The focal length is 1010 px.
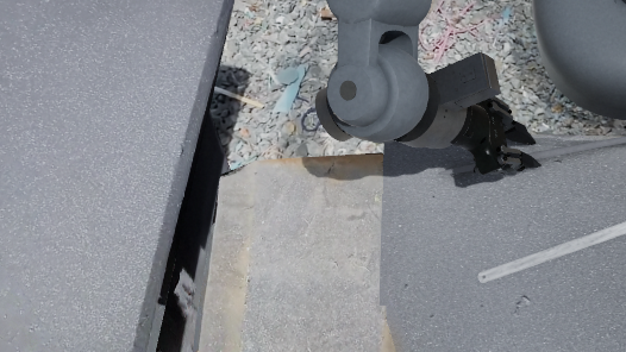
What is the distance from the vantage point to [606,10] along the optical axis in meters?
1.988

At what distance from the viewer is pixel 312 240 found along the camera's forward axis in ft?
4.032

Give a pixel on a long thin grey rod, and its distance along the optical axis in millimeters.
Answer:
(571, 150), 1190 millimeters

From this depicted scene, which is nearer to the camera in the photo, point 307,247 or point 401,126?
point 401,126

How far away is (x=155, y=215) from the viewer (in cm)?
153.1

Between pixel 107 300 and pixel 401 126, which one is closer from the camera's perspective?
pixel 401 126

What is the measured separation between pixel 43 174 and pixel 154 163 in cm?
18.1

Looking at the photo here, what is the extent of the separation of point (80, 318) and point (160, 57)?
436 mm

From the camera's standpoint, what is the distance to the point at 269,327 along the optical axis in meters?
1.203

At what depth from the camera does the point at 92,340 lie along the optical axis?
4.842 ft

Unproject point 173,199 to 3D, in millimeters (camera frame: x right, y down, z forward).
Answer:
(-212, 35, 1536)

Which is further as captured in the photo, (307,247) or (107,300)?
(107,300)

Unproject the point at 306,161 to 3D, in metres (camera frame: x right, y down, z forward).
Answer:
(-0.008, -0.019, 1.267)

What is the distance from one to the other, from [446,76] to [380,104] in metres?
0.098

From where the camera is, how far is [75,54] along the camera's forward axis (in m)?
1.671

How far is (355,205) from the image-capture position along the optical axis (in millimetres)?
1233

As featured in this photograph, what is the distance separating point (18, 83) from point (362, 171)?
707 millimetres

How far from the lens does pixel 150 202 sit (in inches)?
60.64

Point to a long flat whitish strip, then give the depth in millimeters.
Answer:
(603,237), 1152 millimeters
